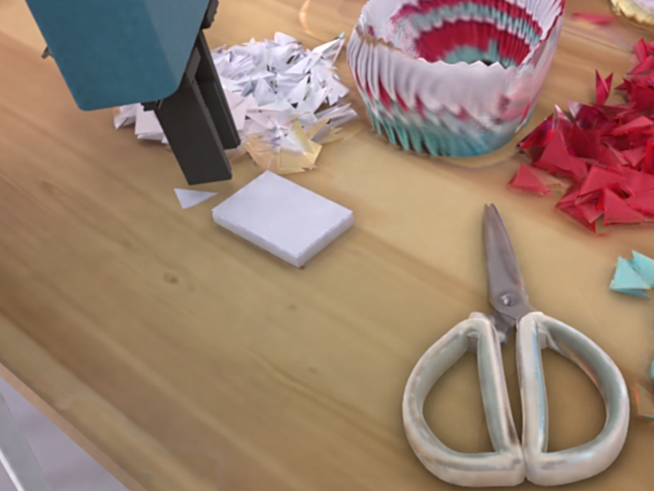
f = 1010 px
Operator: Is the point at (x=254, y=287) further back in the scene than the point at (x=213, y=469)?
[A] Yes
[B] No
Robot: [A] Yes
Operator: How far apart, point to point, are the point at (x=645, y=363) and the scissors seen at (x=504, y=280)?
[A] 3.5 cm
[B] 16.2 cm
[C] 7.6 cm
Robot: [C] 7.6 cm
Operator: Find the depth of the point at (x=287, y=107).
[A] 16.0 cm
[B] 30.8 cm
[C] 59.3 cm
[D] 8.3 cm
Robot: [C] 59.3 cm
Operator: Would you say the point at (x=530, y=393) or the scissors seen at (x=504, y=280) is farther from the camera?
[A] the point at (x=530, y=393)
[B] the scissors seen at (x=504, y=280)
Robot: [B] the scissors seen at (x=504, y=280)
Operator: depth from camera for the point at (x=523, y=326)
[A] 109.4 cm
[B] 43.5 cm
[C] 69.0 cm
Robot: [B] 43.5 cm
